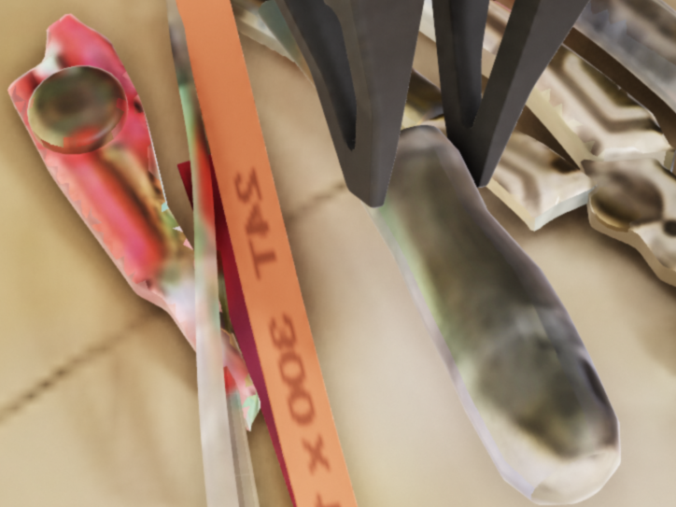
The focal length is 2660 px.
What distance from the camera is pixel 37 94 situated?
0.735 meters

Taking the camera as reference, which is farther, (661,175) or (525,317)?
(661,175)

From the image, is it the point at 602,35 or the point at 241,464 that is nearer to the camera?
the point at 241,464

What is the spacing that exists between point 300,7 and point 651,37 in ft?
0.370

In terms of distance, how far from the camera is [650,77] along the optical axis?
0.730m

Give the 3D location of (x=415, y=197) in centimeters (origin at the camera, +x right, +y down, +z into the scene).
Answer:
(2.0, -1.4, 67.2)

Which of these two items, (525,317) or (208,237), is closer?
(525,317)

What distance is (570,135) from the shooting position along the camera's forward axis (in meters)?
0.728

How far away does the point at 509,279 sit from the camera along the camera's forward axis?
0.656 m

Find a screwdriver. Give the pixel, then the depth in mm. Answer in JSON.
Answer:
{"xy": [548, 455], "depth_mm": 633}

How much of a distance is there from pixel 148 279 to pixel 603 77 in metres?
0.137

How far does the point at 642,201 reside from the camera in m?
0.714

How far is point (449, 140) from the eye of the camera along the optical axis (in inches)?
27.42

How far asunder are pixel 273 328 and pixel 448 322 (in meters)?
0.063

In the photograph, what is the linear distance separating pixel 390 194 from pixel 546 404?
74 mm

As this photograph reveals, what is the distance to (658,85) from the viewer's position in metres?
0.728

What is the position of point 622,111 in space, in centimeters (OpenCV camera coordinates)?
(7.8, -3.9, 72.5)

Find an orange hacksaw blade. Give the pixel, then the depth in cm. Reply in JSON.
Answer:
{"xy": [309, 483], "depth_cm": 67.9}

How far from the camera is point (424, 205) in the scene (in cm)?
67.1

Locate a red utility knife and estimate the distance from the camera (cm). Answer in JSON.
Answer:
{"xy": [102, 181], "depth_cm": 72.7}
